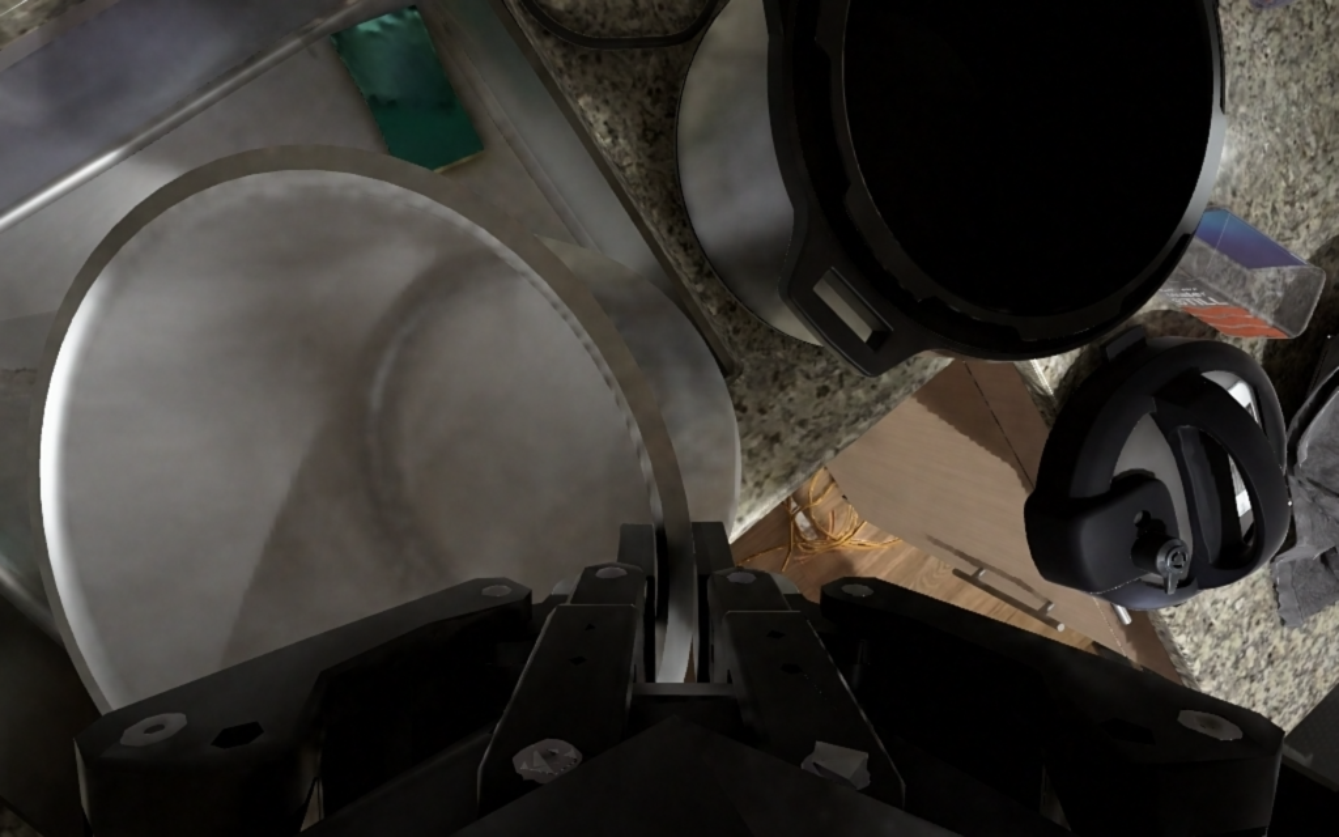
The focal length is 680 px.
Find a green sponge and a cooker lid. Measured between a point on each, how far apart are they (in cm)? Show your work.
Green sponge: at (416, 118), depth ~ 52.3 cm
Cooker lid: at (1148, 517), depth ~ 52.3 cm
Gap in the image plane ~ 63.8 cm
Depth gap = 52.3 - 52.3 = 0.0 cm
Total distance = sqrt(gap in the image plane**2 + depth gap**2) = sqrt(63.8**2 + 0.0**2) = 63.8 cm
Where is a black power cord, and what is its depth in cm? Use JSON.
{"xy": [710, 8], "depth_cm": 40.8}
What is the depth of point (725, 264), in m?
0.392
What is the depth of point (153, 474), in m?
0.221
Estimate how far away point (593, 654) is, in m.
0.081
